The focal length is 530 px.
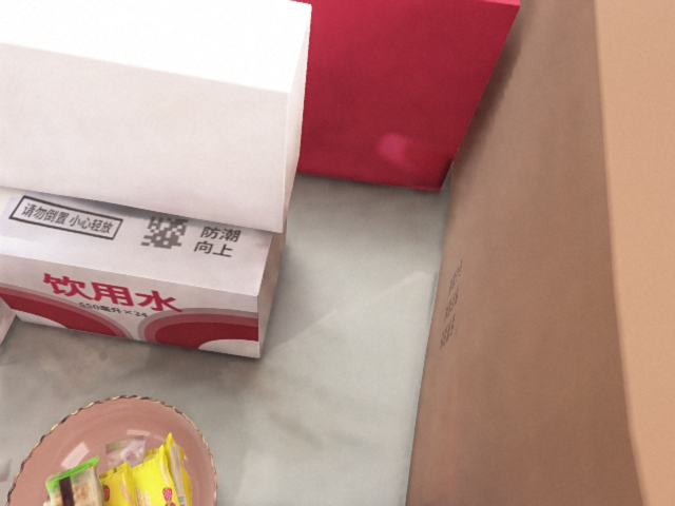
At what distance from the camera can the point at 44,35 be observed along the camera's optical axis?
17.88 inches

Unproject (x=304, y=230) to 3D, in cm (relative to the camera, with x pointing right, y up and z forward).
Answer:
(-5.4, 3.7, 86.7)

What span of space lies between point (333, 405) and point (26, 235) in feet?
1.410

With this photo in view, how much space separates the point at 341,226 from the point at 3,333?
19.99 inches

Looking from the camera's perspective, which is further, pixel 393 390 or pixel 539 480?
pixel 393 390

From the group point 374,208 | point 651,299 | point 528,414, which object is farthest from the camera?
point 374,208

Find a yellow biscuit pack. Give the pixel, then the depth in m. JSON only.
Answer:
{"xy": [178, 453], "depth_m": 0.632}

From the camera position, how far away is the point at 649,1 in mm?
449

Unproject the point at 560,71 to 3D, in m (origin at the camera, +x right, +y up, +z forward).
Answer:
(0.204, 0.166, 0.484)

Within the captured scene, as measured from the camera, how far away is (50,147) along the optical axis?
55.3cm

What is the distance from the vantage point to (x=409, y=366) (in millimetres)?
764

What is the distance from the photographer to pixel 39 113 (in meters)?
0.512

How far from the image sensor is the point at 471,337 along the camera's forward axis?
0.553 meters

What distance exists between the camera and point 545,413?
1.121 feet

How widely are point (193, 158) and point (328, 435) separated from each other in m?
0.396

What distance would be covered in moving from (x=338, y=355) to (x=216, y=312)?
0.206m

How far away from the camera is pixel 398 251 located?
86.7 cm

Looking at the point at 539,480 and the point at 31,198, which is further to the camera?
the point at 31,198
